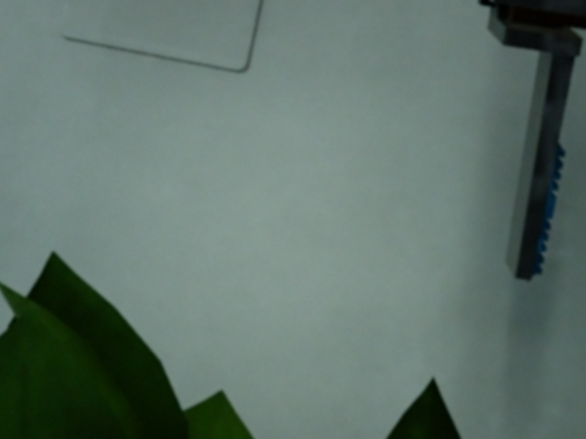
Find the distance between pixel (395, 157) and pixel (466, 47). Use meters.
=> 0.065 metres
Is pixel (493, 17) or is pixel (141, 35) the farther one from the camera?
=> Pixel (141, 35)
Along the viewing direction, how far away is pixel (395, 157)? Use meters.
=> 0.801 metres
Any idea how far pixel (322, 261) is from pixel (416, 0)? Use meters.
=> 0.137 metres
Camera distance of pixel (174, 302)? Use meters.
=> 0.755 metres
